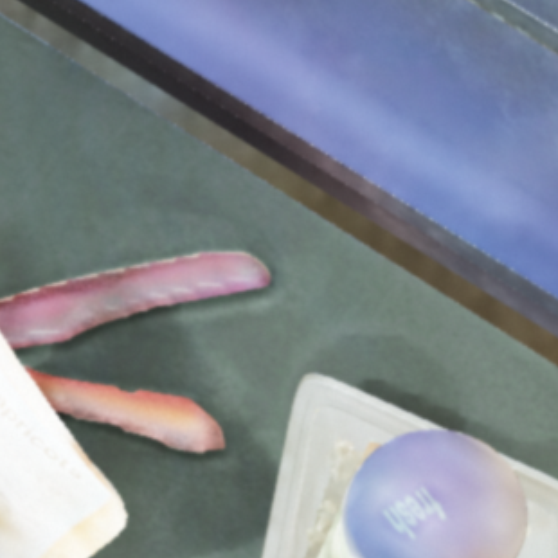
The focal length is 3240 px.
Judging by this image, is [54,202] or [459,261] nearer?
[54,202]

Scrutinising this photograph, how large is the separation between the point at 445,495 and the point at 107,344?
0.240 meters

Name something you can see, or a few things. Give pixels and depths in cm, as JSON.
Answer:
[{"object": "long curved strip", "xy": [143, 287], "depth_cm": 169.9}, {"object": "tub", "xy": [402, 533], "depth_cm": 152.3}, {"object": "orange-red strip", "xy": [112, 404], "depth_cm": 166.8}]

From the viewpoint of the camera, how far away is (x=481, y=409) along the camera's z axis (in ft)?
5.570

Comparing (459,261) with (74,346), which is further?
(459,261)

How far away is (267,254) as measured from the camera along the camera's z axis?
1724 mm

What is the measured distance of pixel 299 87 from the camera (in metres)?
2.130

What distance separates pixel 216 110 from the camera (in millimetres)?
2193

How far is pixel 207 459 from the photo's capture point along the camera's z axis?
1.668 metres

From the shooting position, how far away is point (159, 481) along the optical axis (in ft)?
5.447

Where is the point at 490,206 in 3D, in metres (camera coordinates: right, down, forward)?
(0.137, -0.047, 2.106)

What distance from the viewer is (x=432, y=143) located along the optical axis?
2122 mm

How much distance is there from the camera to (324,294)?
171.8 cm

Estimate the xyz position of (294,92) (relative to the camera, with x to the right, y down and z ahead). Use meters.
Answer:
(0.010, -0.122, 2.128)

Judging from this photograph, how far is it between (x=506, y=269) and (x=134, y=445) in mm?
485

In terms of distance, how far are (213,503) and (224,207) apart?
0.170 metres

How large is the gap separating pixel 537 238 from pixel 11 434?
2.157 feet
